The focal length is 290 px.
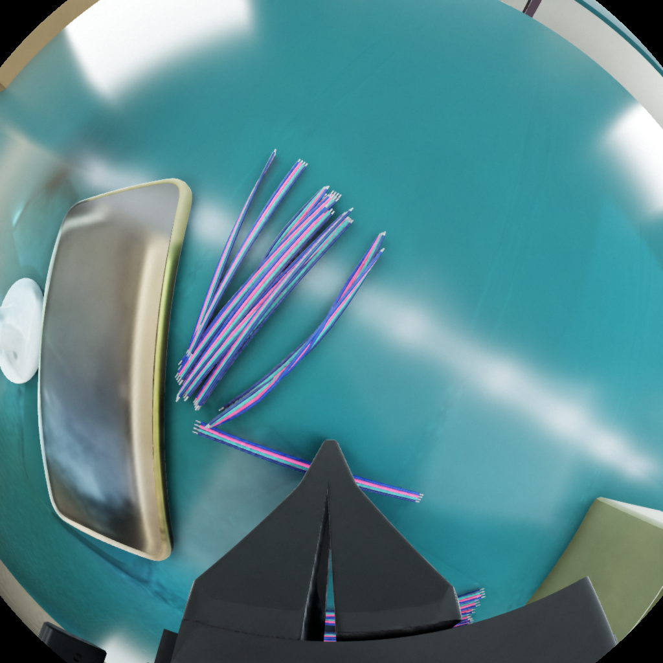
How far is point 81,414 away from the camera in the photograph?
0.319ft

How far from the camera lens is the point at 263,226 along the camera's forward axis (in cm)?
11.2

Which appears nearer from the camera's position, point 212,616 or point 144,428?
point 212,616

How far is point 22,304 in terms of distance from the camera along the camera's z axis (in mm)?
102

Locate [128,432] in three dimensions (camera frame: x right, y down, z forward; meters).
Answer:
(-0.086, 0.043, 0.098)

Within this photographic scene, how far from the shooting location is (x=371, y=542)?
45mm

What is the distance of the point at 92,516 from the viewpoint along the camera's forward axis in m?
0.092

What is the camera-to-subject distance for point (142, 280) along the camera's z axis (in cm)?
10.3

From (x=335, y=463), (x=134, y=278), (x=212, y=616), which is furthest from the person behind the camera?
(x=134, y=278)

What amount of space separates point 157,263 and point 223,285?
1.23 inches

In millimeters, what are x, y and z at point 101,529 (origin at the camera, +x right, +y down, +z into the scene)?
(-118, 102, 91)

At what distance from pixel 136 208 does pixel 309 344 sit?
10.4 cm

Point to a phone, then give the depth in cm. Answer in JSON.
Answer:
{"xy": [103, 254], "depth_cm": 10.4}

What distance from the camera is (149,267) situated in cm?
10.4

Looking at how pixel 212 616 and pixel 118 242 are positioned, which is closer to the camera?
pixel 212 616

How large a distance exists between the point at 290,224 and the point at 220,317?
4.7cm

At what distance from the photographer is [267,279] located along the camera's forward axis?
10.6 centimetres
